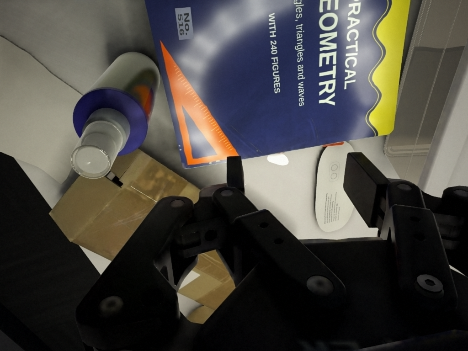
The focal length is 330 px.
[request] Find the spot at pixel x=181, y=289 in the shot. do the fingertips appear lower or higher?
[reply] In the shot, the fingertips appear higher than the spot at pixel x=181, y=289.
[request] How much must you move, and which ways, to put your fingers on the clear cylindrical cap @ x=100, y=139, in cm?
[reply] 10.6 cm left, 0.8 cm up and 2.3 cm forward.
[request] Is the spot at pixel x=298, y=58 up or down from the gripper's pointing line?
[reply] For pointing at the spot at pixel x=298, y=58, the required vertical shift in the gripper frame is up.
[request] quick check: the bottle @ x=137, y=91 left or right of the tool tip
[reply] Pretty sure it's left.
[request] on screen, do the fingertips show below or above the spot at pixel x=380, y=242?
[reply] The fingertips appear above the spot at pixel x=380, y=242 in the photo.
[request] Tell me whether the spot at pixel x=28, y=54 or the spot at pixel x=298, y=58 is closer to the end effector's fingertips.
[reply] The spot at pixel x=298, y=58 is nearer.
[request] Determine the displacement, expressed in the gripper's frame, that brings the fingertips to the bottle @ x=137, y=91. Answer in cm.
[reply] Move the gripper 10.0 cm left, 2.1 cm up and 9.1 cm forward.
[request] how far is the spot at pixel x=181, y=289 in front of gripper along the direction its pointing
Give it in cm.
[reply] 18.0 cm or so.
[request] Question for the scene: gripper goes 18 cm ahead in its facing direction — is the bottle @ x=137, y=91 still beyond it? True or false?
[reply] false
